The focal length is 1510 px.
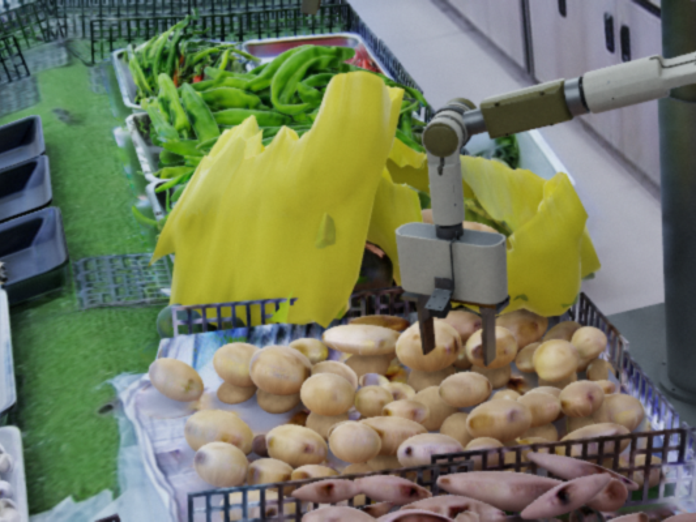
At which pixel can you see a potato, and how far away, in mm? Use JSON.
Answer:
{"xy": [466, 385], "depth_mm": 2019}

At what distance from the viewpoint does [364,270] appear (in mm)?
2321

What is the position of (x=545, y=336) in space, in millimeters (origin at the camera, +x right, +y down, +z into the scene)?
(296, 113, 2272)

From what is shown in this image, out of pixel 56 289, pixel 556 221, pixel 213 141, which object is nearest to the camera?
pixel 556 221

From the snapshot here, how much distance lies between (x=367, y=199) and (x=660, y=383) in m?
0.819

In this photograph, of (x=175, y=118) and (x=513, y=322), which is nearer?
(x=513, y=322)

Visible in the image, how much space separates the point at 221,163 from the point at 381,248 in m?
0.297

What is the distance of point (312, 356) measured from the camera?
2207 mm

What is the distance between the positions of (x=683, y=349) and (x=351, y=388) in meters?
0.837

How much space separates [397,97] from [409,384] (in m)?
0.421

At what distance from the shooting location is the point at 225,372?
7.018ft

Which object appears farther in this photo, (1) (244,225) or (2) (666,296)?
(2) (666,296)

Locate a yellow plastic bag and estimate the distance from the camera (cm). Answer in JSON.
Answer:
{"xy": [340, 142], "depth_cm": 215.1}

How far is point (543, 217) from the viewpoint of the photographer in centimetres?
217.8

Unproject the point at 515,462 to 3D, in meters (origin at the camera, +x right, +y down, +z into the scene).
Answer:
(0.219, 0.264, 1.977)

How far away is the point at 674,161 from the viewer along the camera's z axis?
2507mm

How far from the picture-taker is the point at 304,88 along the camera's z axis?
287.3 centimetres

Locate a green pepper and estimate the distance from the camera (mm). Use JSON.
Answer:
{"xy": [285, 71], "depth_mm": 2913}

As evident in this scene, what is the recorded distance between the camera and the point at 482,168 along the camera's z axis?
7.664ft

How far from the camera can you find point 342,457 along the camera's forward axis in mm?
1915
